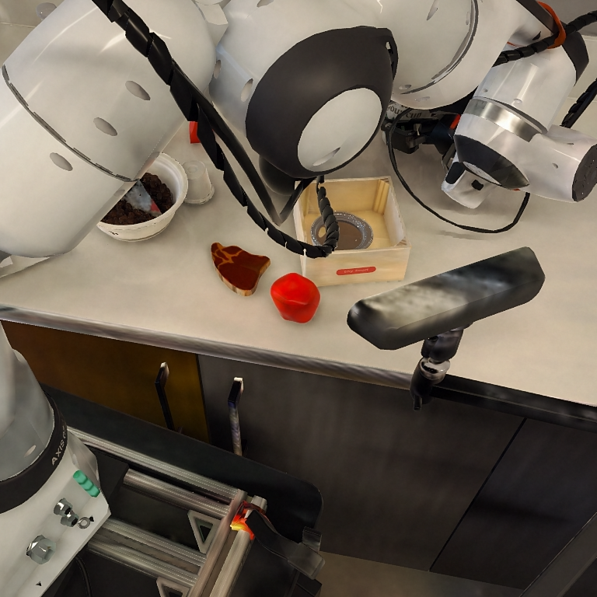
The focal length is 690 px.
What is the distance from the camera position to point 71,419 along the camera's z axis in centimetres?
87.4

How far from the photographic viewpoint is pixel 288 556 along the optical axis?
28.06 inches

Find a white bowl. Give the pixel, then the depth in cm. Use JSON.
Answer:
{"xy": [173, 173], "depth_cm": 95.0}

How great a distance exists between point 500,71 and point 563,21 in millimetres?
416

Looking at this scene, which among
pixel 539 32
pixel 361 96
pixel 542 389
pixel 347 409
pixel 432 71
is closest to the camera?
pixel 361 96

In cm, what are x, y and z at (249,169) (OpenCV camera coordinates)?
(-2.8, -7.4, 39.5)

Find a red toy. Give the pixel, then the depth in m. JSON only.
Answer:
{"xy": [288, 295], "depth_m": 0.829}

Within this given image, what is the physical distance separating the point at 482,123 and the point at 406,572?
1099mm

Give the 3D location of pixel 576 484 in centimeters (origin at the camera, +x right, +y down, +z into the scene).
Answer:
(40.5, 27.1, 99.9)

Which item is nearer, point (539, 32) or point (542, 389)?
point (539, 32)

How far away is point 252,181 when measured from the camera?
0.407 meters

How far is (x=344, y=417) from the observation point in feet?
3.154

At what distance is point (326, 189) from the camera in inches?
36.90

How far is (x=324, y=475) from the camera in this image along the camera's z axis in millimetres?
1130

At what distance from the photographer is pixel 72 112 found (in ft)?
1.338

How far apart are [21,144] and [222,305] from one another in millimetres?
477

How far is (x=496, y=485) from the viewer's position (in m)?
1.047

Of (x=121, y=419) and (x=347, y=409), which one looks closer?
(x=121, y=419)

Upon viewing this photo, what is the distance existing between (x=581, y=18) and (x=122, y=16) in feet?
1.858

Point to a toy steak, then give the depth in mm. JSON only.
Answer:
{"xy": [240, 270], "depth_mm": 894}
